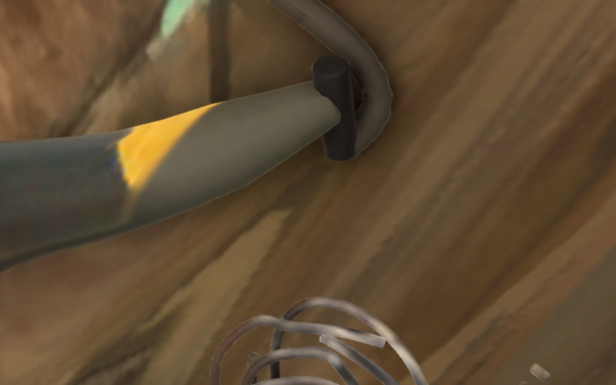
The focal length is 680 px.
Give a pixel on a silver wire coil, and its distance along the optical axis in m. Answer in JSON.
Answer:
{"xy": [344, 349], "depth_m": 0.096}

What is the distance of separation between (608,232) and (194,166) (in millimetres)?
100

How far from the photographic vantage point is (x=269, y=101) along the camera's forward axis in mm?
137

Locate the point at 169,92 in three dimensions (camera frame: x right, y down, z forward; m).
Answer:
(-0.031, -0.022, 0.152)

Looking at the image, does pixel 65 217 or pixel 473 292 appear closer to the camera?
pixel 65 217

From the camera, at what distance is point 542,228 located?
16.3 centimetres

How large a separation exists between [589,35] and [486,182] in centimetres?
3.9

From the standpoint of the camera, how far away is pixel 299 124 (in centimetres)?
13.6

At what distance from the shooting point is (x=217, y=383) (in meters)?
0.103

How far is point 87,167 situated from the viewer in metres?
0.136

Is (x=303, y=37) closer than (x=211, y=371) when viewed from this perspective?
No

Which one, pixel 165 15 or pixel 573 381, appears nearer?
pixel 165 15

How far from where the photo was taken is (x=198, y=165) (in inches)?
5.34

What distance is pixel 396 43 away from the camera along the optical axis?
14.6 centimetres

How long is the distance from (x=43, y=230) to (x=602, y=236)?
0.127 meters

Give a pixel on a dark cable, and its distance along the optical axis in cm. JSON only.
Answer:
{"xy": [372, 78], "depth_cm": 14.3}

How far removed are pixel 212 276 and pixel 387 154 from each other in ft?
0.177

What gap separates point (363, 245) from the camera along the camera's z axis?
0.545ft

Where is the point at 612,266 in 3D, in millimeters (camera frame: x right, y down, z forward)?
(75, 18, 167)
